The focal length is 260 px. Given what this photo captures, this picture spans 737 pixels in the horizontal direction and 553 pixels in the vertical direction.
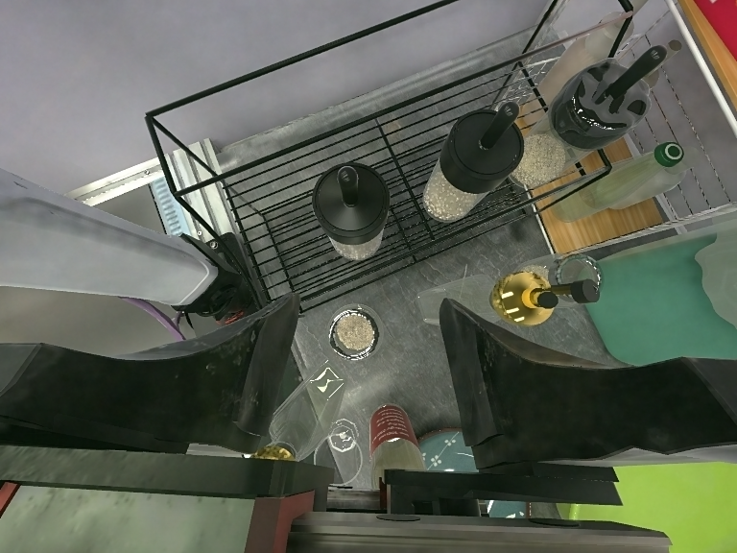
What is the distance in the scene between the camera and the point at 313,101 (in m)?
0.495

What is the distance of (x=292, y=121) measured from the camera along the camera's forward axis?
1.704 ft

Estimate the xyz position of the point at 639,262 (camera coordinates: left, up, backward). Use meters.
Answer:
(-0.355, 0.018, -0.338)

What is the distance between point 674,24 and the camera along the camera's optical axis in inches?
15.35

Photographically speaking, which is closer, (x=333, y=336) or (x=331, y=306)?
(x=333, y=336)

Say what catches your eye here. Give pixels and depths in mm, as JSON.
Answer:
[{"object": "wire shelf", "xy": [581, 237], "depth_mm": 445}, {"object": "clear glass bottle", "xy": [317, 404], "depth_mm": 256}, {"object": "black wire rack", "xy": [273, 67], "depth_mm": 219}]

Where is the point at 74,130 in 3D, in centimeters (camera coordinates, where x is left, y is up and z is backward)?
(43.1, 21.4, -37.7)

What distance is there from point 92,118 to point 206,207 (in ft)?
0.577

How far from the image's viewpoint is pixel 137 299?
236 mm

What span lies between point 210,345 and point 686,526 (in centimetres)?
72.0

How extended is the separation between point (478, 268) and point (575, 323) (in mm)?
184

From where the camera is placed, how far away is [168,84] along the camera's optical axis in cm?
37.0

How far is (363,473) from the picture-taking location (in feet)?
1.332

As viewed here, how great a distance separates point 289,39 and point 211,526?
1.715 ft

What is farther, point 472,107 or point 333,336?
point 472,107

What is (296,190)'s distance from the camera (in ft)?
1.524

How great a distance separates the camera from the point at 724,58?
21.5cm

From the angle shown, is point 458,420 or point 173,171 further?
point 173,171
